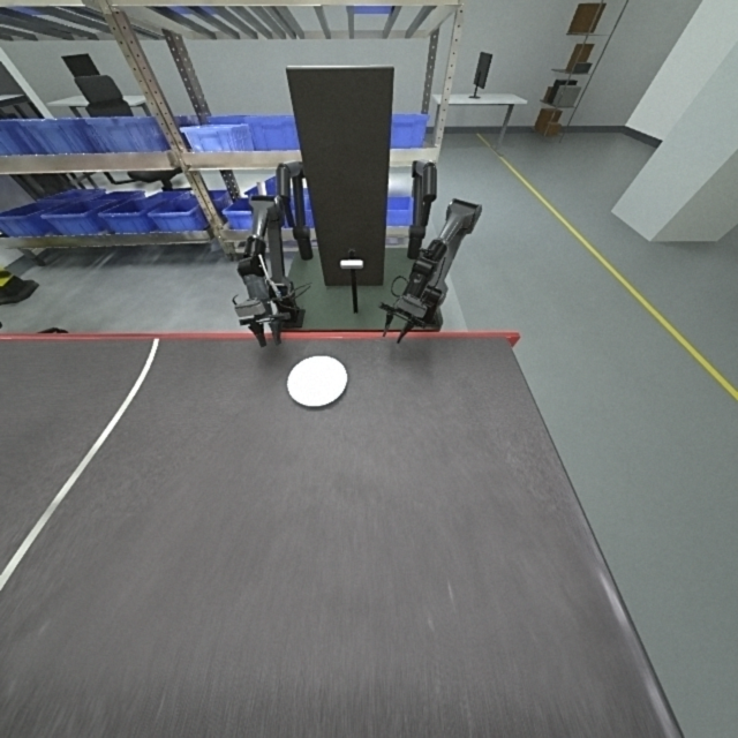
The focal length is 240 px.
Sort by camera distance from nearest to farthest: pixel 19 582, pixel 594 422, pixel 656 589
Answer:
pixel 19 582, pixel 656 589, pixel 594 422

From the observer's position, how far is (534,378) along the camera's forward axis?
1762 mm

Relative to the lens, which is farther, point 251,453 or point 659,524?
point 659,524

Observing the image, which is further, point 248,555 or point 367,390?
point 367,390

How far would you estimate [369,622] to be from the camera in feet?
1.60

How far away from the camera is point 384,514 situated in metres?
0.59

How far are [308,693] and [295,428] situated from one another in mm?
510

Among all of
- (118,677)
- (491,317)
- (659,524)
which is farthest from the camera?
(491,317)

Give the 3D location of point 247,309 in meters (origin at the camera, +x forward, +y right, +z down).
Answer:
(0.658, -0.333, -0.162)

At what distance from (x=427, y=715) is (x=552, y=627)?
0.941 ft

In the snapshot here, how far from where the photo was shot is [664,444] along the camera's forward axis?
58.50 inches

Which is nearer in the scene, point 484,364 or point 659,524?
point 484,364

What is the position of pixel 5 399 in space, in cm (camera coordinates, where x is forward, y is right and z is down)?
(77.7, -117.6, 9.9)

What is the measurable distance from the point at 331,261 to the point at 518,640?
4.185 feet

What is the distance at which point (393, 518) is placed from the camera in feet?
1.93

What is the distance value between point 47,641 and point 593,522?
1.98m

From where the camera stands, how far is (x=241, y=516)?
1.942 ft

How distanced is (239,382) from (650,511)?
83.57 inches

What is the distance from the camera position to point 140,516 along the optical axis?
0.59 m

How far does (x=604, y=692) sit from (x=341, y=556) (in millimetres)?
525

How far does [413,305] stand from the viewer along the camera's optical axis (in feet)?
2.18

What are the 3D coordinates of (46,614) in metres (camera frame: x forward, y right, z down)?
(0.495, -0.663, 0.504)

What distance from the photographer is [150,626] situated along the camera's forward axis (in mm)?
484
